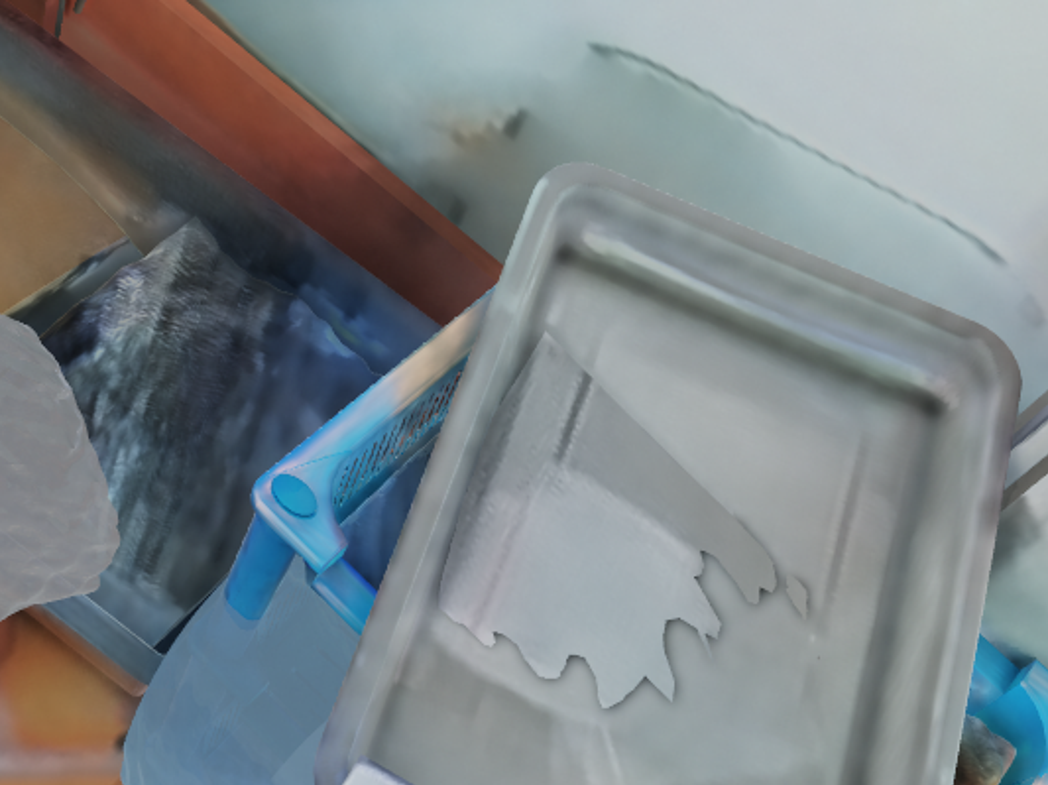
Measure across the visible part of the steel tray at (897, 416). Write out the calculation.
True size ≈ 21.3 cm
Edge pixels: (426, 464), (971, 675)
Size in pixels = √((971 - 426)² + (675 - 464)²) = 584 px
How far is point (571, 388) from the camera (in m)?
0.679
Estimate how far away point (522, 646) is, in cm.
62.5
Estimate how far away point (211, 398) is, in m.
0.928
